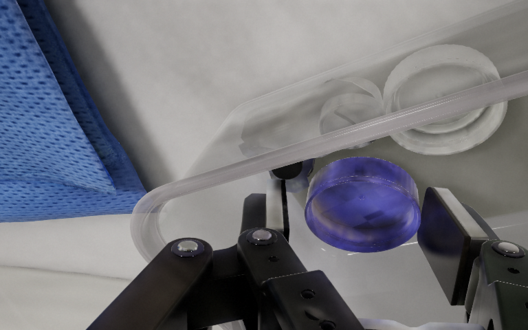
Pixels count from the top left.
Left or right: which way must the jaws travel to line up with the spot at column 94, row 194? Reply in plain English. Relative to the end effector, the spot at column 94, row 194 falls on the left.
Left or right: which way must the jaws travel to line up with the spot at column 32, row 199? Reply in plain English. Relative to the end effector, the spot at column 32, row 199 falls on the left.
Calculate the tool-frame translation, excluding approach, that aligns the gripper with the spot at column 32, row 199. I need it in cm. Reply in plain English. To center the spot at column 32, row 199 on the tool axis, the gripper moves 13.0cm to the left and 1.2cm down.
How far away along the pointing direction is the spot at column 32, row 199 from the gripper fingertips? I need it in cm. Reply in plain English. Ignoring sideways offset, the spot at column 32, row 199 is ahead of the fingertips along the approach axis by 2.8cm.
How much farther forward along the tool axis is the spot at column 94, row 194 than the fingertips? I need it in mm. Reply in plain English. Ignoring sideways offset, the spot at column 94, row 194 is ahead of the fingertips along the approach axis by 22mm.
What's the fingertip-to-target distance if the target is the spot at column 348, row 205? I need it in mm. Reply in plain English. The separation between the fingertips and the spot at column 348, row 205 measures 9mm.
